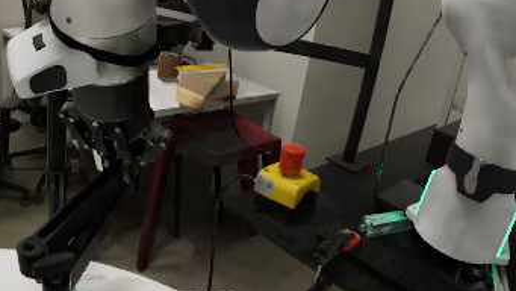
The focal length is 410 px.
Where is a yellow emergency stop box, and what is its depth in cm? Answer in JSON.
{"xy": [300, 197], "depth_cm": 59.9}
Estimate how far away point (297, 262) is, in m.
1.859
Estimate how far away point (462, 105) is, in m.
1.266
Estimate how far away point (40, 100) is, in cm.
186.8
